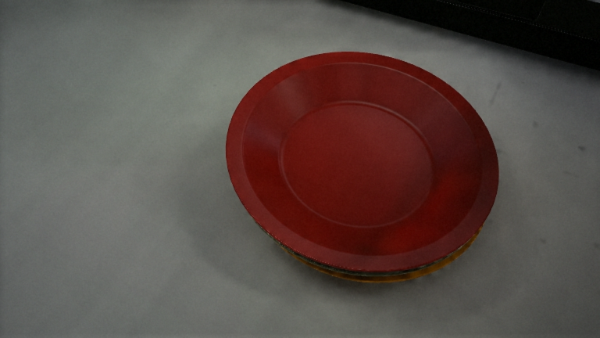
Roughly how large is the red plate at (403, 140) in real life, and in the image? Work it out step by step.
Actual size ≈ 17.4 cm
Edge pixels: (226, 161), (498, 161)
Size in the image = 498 - 226 = 272 px
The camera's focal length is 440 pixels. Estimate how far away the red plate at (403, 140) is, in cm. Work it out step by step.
Distance = focal length × actual size / size in the image = 440 × 17.4 / 272 = 28.1 cm
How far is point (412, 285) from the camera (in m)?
0.270
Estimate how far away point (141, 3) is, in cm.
47.2
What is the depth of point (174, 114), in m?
0.365
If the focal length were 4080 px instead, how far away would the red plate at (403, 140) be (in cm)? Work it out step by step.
Distance = focal length × actual size / size in the image = 4080 × 17.4 / 272 = 261.0 cm
